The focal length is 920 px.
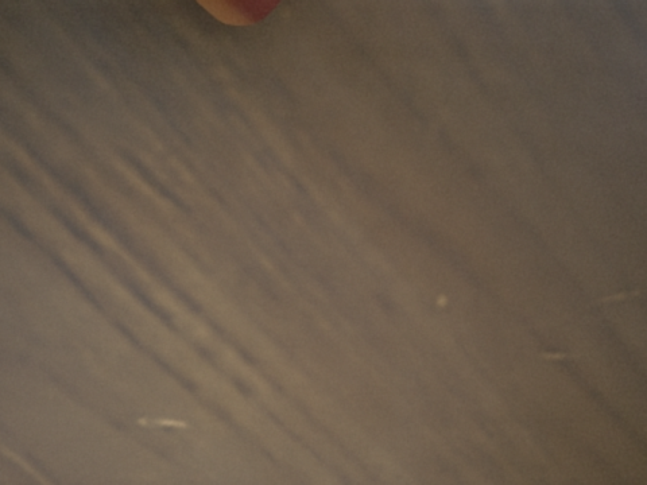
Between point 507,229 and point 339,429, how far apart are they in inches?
1.94

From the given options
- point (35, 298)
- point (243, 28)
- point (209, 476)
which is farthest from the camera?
point (209, 476)

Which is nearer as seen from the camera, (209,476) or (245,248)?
(245,248)

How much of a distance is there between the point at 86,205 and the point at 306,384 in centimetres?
5.1

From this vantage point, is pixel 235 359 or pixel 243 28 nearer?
pixel 243 28

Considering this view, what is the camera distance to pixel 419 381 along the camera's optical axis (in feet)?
0.543

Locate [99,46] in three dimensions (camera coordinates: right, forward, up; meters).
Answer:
(-0.033, 0.133, 0.029)

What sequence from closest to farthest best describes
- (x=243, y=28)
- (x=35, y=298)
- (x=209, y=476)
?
(x=243, y=28), (x=35, y=298), (x=209, y=476)

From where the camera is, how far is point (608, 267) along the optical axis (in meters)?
0.156

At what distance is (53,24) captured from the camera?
0.431ft

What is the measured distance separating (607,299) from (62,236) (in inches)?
3.63

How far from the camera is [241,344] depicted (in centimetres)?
16.0

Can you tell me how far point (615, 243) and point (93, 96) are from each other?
87 mm

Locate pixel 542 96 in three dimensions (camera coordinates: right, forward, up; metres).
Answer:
(0.033, 0.141, 0.022)

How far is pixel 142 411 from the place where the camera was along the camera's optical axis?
0.166m

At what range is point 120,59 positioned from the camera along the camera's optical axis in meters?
0.134

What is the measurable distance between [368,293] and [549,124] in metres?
0.040

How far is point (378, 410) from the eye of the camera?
168 mm

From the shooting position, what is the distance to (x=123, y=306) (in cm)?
15.5

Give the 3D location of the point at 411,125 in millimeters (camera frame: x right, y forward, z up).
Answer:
(14, 142, 18)

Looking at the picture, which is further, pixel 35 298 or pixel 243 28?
pixel 35 298

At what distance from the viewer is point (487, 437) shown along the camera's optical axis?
6.79 inches
